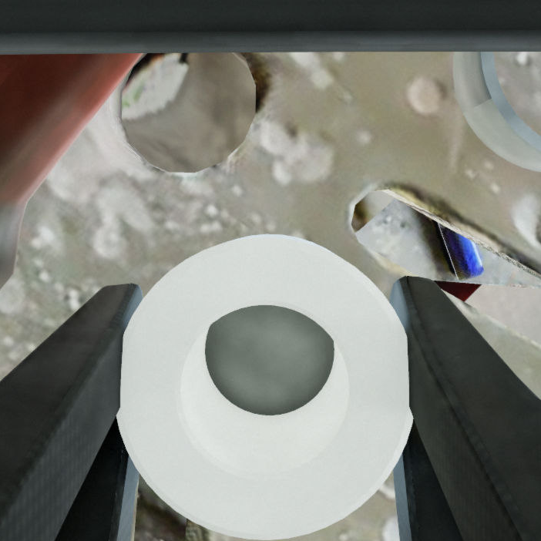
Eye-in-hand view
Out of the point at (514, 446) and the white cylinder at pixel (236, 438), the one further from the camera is the white cylinder at pixel (236, 438).
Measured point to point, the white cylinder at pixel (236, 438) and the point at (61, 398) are 0.036 meters apart.
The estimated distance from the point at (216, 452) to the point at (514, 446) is 0.041 meters.
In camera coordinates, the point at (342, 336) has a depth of 0.100 meters.
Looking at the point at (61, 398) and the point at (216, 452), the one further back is the point at (216, 452).
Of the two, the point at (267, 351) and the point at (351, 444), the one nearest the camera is the point at (351, 444).
